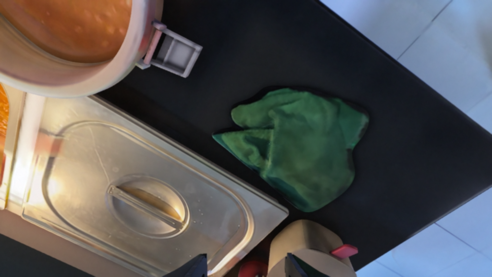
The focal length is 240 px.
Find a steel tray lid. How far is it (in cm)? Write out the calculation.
Pixel: (84, 159)
Endpoints: (35, 143), (238, 262)
Span in the image = √((238 − 35)² + (262 − 143)²) = 235 px
Real span ≈ 34.1 cm
Distance from the camera = focal length × real span / span in the image = 240 × 34.1 / 235 = 34.8 cm
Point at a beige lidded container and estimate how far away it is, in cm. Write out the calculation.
Pixel: (319, 233)
Endpoints: (270, 249), (334, 232)
Span in the image = √((334 − 270)² + (249 − 232)²) = 66 px
Real span ≈ 9.9 cm
Distance from the camera = focal length × real span / span in the image = 240 × 9.9 / 66 = 36.0 cm
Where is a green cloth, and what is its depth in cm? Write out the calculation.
Pixel: (280, 127)
Endpoints: (254, 94), (353, 178)
Span in the image = √((353 − 254)² + (178 − 94)²) = 130 px
Real span ≈ 17.1 cm
Distance from the camera = focal length × real span / span in the image = 240 × 17.1 / 130 = 31.6 cm
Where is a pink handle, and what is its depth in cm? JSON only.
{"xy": [343, 253], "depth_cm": 30.0}
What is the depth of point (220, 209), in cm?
34.9
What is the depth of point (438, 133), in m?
0.284
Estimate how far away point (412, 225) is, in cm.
34.7
